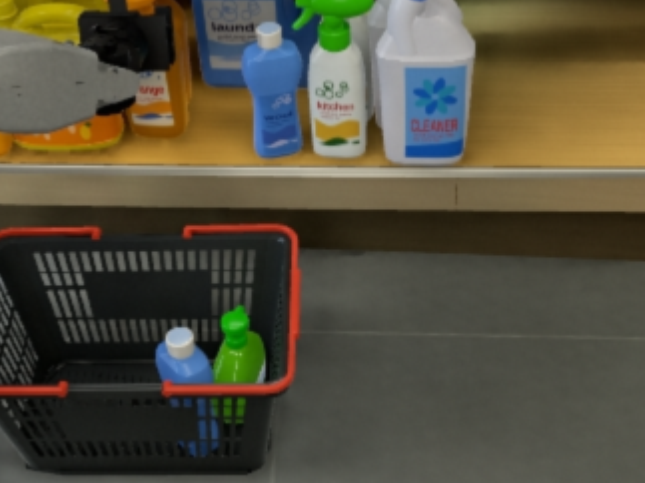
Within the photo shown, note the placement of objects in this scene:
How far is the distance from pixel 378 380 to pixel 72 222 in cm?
49.8

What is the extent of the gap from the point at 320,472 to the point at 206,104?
21.72 inches

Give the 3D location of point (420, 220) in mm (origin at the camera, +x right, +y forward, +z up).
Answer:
(131, 1480, 28)

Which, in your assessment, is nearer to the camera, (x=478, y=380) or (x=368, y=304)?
(x=478, y=380)

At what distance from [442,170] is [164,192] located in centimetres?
35.9

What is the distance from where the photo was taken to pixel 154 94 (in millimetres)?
1404

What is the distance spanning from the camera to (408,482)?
1237 millimetres

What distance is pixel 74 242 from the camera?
49.83 inches

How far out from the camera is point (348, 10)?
1.28 metres

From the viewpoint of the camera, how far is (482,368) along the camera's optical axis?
1.36 m

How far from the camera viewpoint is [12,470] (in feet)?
4.12

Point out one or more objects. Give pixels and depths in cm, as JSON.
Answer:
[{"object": "white cleaner bottle", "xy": [418, 126], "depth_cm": 134.6}]

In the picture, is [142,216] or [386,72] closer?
[386,72]

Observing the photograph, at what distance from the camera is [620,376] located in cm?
134.9

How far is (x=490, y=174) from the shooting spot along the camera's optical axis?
4.538 ft

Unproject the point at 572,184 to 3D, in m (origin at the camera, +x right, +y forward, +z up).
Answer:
(0.309, 1.376, 0.070)

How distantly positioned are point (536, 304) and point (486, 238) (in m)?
0.12
